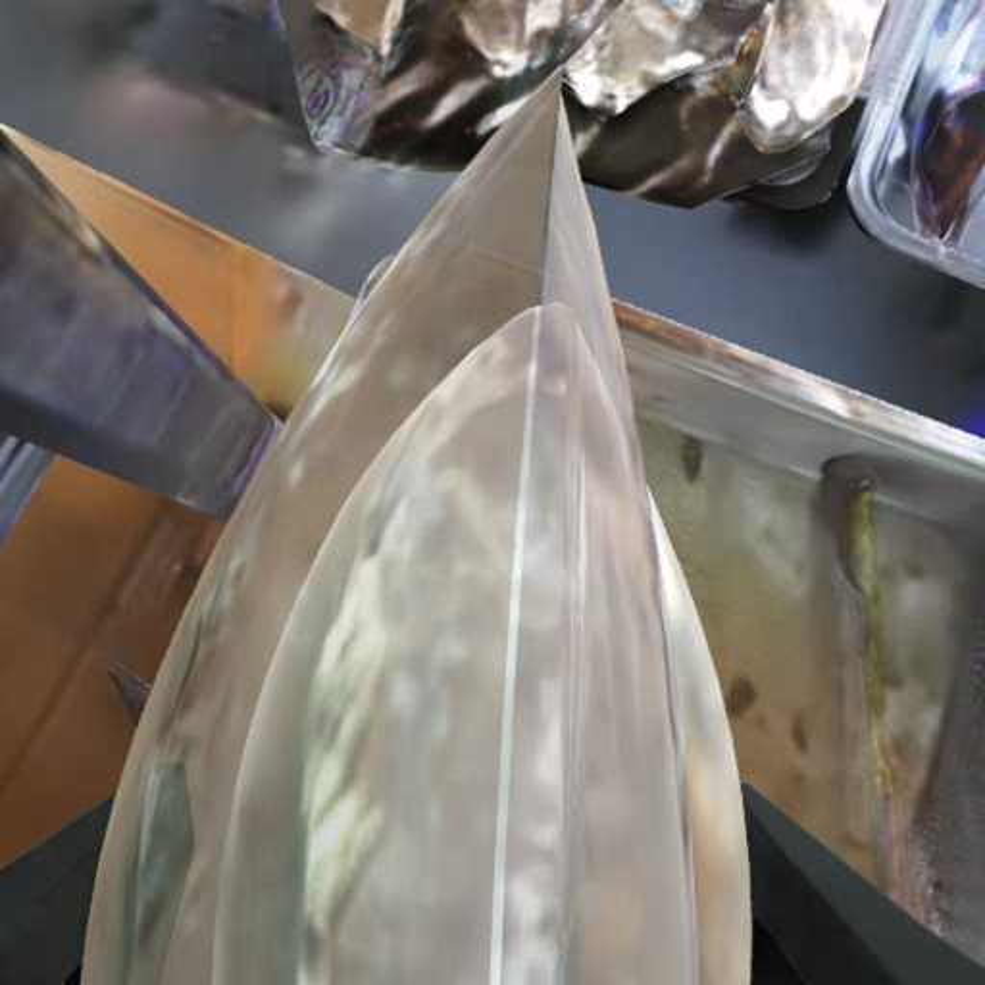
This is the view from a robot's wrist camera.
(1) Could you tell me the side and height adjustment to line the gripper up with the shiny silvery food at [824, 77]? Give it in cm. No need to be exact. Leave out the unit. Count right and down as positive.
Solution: [+18, -10]
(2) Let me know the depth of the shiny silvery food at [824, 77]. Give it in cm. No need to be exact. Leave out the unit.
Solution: 43
